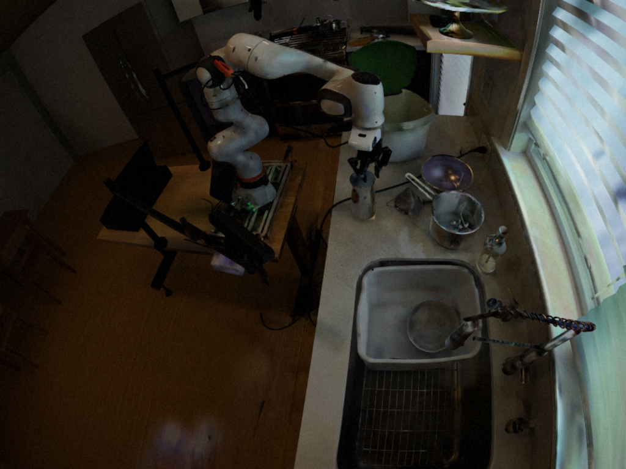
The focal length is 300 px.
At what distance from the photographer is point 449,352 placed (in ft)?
2.936

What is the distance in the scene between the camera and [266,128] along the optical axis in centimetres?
108.4

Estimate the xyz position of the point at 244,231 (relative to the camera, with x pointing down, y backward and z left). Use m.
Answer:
(-0.006, -0.587, 0.138)

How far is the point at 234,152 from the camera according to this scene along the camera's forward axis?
1.062m

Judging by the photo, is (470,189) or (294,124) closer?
(470,189)

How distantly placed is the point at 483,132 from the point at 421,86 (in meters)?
1.475

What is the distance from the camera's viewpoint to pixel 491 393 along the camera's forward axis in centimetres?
62.3

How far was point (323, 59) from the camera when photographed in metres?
0.751

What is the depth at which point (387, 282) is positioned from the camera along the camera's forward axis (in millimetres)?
961

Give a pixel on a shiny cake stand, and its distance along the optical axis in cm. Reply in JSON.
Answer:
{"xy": [450, 5], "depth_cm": 57.8}

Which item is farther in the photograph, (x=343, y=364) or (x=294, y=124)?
(x=294, y=124)

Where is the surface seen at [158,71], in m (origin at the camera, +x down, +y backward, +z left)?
(-0.774, -1.138, 0.733)

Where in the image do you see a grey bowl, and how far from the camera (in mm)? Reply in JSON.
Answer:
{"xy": [422, 320], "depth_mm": 976}

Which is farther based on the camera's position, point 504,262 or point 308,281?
point 308,281

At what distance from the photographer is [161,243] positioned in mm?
1309

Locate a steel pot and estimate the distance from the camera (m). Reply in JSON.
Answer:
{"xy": [464, 203], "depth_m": 0.893}

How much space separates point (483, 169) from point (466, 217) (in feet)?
0.972

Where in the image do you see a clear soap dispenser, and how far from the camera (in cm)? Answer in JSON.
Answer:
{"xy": [485, 259], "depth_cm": 77.3}

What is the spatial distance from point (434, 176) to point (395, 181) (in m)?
0.158

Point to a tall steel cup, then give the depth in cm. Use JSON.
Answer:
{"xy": [364, 201], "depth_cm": 93.4}

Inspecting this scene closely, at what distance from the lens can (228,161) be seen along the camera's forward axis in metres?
1.092

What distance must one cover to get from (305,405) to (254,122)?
952mm
